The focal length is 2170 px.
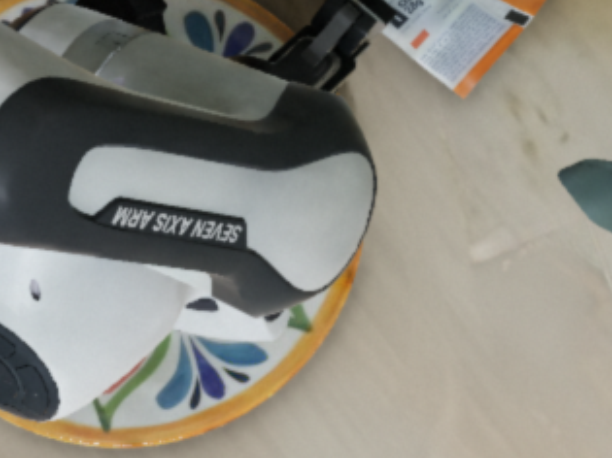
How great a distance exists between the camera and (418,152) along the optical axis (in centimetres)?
122.1

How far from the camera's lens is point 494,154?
1.22 meters

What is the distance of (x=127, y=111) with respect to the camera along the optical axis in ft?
2.52

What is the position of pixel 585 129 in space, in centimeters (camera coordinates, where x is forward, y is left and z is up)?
(122.5, -15.8, 5.6)

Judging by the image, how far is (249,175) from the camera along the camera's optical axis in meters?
0.84

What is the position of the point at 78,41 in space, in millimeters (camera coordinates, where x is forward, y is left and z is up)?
(917, 96, 79)

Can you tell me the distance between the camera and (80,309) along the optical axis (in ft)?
3.09

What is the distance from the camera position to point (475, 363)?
3.972 feet

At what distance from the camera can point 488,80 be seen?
1226 millimetres

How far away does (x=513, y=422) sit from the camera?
1208mm

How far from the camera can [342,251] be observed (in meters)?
0.91

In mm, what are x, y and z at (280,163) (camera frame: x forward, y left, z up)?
(855, 10, 26)
